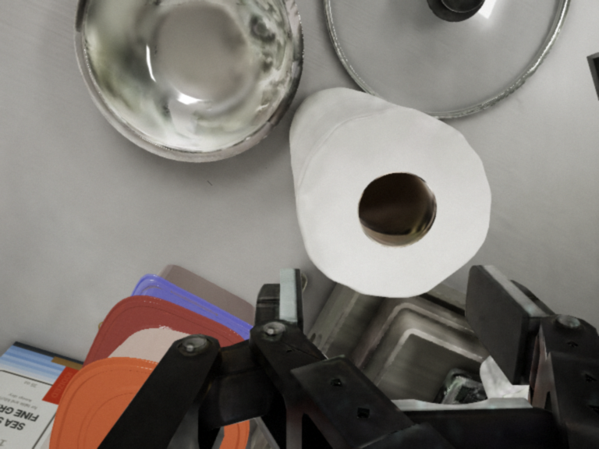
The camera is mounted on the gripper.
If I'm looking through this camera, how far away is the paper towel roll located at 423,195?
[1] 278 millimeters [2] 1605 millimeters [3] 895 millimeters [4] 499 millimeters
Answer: [1] 278 millimeters
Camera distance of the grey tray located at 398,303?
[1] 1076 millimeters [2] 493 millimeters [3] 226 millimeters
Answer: [2] 493 millimeters
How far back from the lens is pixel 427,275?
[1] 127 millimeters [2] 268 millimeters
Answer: [2] 268 millimeters
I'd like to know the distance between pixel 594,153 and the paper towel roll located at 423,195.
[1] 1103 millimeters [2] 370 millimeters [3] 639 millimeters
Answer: [2] 370 millimeters
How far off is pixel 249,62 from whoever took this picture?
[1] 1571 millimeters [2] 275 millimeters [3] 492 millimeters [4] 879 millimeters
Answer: [3] 492 millimeters
